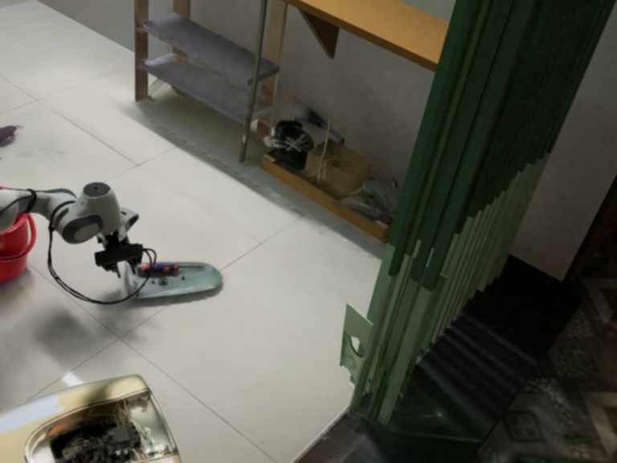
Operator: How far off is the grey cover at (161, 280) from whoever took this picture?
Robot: That's 2.26 m.
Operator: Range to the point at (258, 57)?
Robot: Estimated at 2.54 m.
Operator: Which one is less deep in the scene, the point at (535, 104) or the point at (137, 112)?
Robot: It's the point at (535, 104).
